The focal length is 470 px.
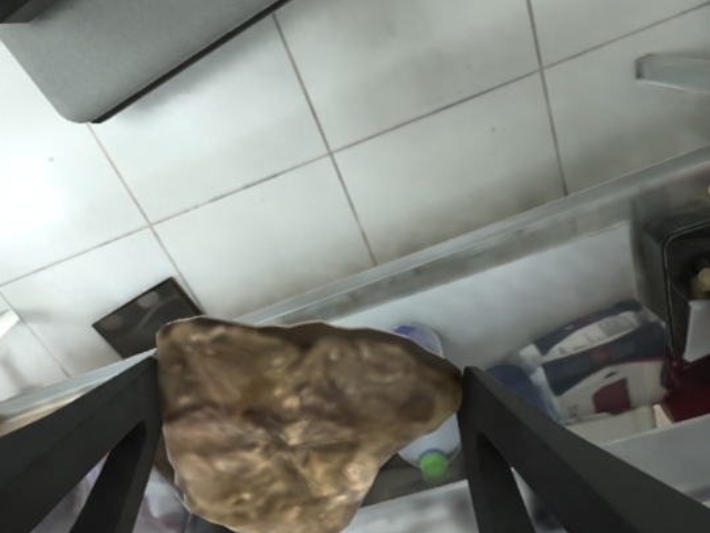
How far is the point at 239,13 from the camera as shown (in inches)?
28.18

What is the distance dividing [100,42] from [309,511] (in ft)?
2.68

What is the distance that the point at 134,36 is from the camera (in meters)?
0.71

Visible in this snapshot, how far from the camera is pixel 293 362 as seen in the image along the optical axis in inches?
4.12

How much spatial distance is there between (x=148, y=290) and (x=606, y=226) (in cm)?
97.7

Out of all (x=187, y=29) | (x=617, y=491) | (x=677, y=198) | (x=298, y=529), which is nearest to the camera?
(x=617, y=491)

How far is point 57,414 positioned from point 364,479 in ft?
0.25

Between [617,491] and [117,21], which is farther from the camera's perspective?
[117,21]

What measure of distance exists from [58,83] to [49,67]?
0.084 feet

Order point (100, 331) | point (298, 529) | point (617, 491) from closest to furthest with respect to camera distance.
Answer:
point (617, 491) → point (298, 529) → point (100, 331)

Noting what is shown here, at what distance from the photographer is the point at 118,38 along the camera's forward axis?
0.71 meters

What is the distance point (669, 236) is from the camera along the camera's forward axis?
0.62 m

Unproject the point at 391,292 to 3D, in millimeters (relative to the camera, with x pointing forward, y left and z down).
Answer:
(721, -53, 38)

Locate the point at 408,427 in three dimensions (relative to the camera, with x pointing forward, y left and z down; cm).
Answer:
(11.6, -1.2, 3.8)

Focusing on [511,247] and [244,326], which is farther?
[511,247]

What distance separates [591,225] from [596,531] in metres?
0.69

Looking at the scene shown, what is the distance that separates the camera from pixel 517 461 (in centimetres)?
8.6

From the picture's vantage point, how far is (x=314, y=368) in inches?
4.14

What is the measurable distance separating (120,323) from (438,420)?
1228mm

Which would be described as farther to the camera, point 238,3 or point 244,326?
point 238,3

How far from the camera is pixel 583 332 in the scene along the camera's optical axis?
70.4 cm

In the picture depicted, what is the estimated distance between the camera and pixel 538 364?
0.70 meters

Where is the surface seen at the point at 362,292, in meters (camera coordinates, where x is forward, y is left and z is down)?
(0.720, -0.009, 0.038)
